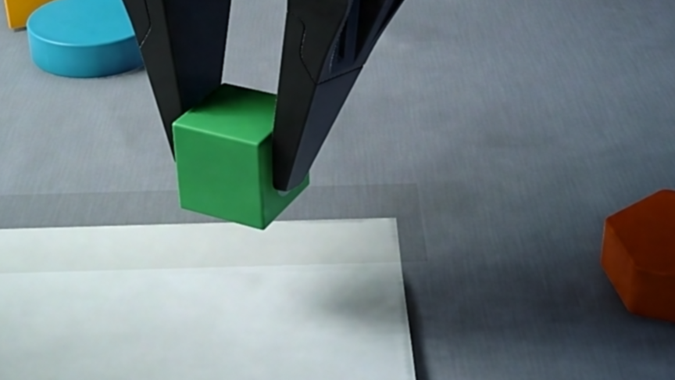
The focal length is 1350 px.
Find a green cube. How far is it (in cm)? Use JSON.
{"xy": [216, 163], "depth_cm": 35.5}
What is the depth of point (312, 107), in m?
0.341
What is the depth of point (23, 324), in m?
0.380
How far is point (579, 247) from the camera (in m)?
0.404
